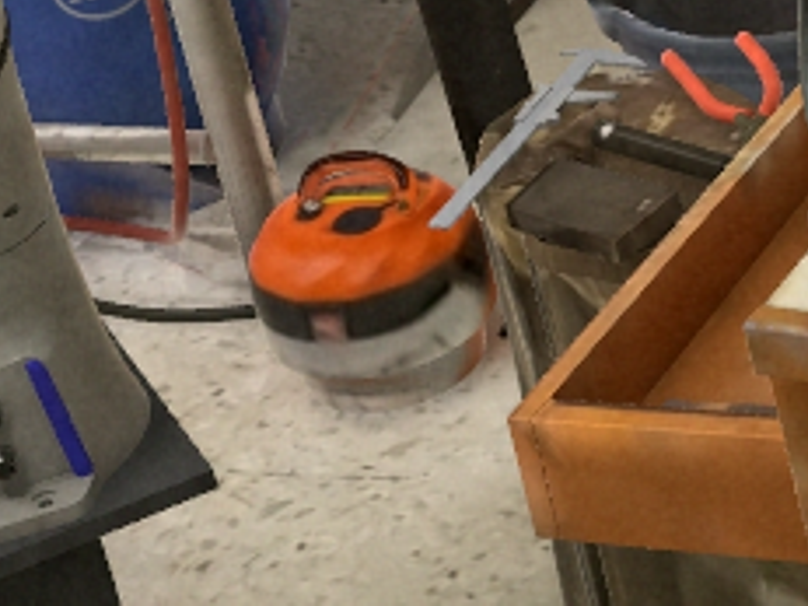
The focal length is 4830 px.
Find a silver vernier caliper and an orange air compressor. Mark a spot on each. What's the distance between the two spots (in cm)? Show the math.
Silver vernier caliper: at (543, 113), depth ≈ 334.4 cm
Orange air compressor: at (428, 303), depth ≈ 375.6 cm
Difference across the image ≈ 18.1 cm
Depth difference = 375.6 - 334.4 = 41.2 cm
Distance = √(difference across the image² + depth difference²) = √(18.1² + 41.2²) = 45.0 cm
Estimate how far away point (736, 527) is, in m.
2.356
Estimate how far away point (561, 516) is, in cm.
241.8
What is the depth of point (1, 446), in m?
2.529
